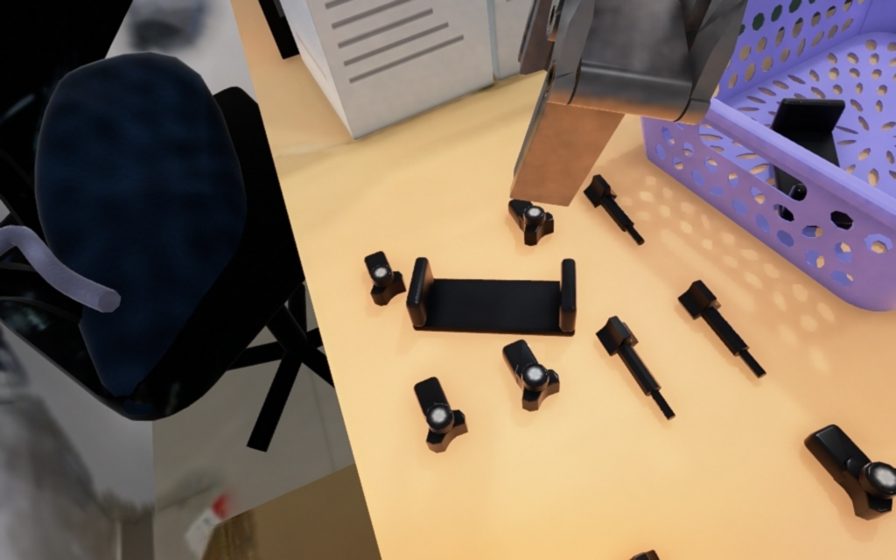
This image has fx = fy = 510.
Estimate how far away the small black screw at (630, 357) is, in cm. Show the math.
True size: about 4.6 cm
Edges: (606, 323), (673, 417)
Apparent size = sqrt((673 - 606)^2 + (417 - 323)^2) = 115 px
Depth = focal length * true size / apparent size = 510 * 4.6 / 115 = 20.4 cm
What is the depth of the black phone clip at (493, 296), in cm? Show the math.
True size: about 7.5 cm
Edges: (406, 296), (576, 297)
Apparent size = sqrt((576 - 406)^2 + (297 - 296)^2) = 170 px
Depth = focal length * true size / apparent size = 510 * 7.5 / 170 = 22.5 cm
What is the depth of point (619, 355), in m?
0.220
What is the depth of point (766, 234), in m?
0.243
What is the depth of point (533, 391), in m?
0.208
